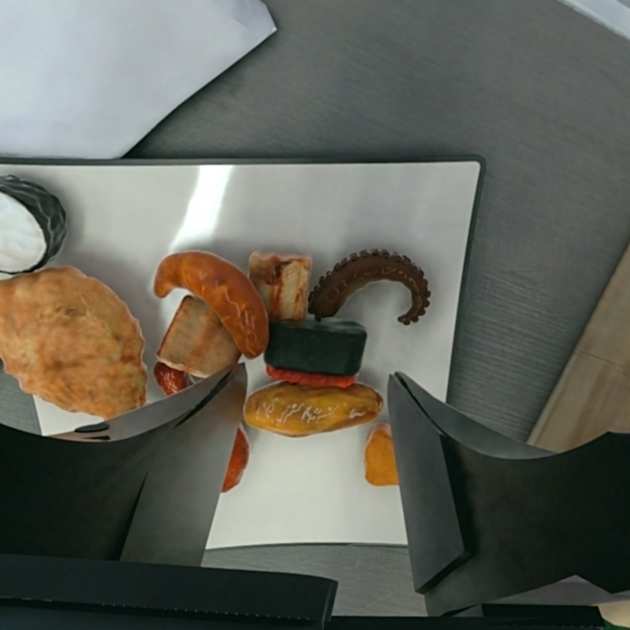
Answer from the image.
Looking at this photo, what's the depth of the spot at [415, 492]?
10.5 cm
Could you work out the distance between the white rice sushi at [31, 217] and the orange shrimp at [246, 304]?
8.6 cm
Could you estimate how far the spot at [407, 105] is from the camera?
17.0 cm
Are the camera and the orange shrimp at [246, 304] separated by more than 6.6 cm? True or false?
true
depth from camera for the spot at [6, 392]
20.0 cm
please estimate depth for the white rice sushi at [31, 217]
13.9 cm
